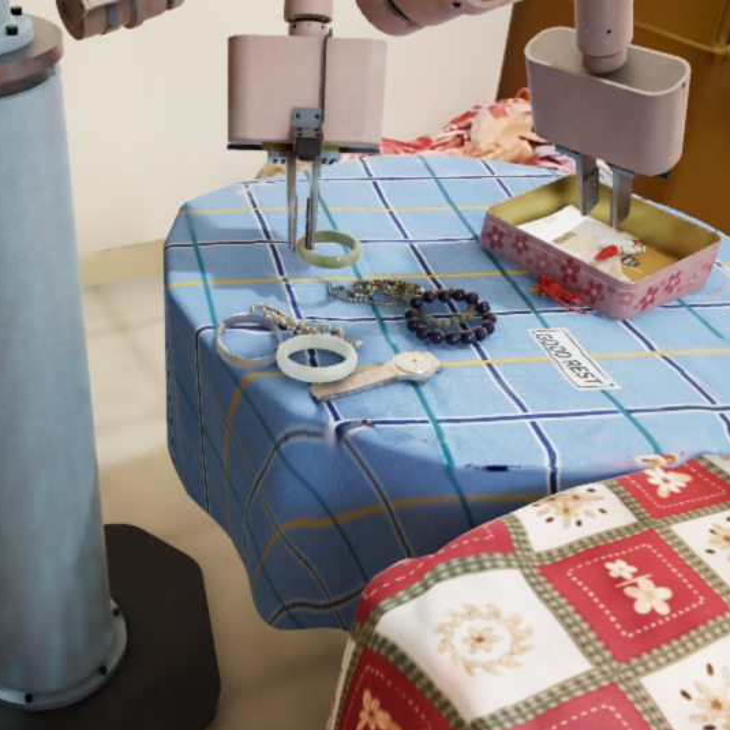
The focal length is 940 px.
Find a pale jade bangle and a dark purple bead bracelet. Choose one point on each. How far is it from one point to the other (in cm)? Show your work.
Pale jade bangle: pixel (304, 341), depth ≈ 87.4 cm
Dark purple bead bracelet: pixel (408, 314), depth ≈ 91.0 cm
Gap in the image plane ≈ 10.5 cm
Depth gap = 91.0 - 87.4 = 3.6 cm
Straight-line distance = √(gap in the image plane² + depth gap²) = √(10.5² + 3.6²) = 11.1 cm
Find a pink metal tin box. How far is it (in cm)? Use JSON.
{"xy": [505, 232], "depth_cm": 102.2}
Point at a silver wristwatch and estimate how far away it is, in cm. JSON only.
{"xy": [415, 362], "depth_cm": 84.3}
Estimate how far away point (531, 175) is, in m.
1.230
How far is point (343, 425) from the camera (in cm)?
79.3
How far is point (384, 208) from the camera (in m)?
1.134
